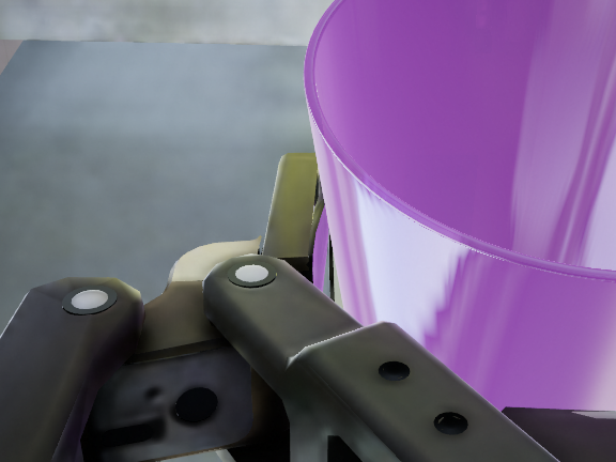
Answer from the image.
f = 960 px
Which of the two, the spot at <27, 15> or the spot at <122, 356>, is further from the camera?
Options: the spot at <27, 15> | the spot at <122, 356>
the spot at <27, 15>
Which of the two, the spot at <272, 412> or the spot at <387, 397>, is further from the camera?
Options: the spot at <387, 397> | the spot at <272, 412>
the spot at <272, 412>
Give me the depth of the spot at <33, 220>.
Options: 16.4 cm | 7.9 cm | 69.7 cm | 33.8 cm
69.7 cm
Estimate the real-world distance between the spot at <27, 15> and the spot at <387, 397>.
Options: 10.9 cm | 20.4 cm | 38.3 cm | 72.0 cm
72.0 cm
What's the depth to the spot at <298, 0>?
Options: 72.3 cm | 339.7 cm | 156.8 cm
72.3 cm
